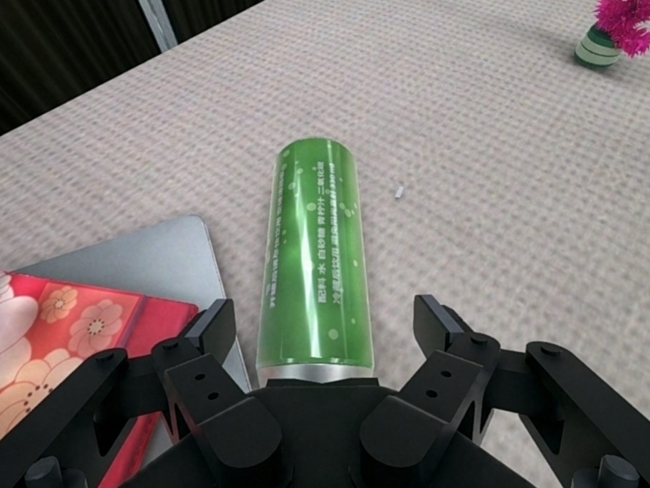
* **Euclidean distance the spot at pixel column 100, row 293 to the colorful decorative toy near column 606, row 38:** 46.4 cm.
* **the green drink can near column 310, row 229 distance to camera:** 15.3 cm.
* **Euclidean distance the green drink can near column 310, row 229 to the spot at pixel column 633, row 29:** 36.3 cm.
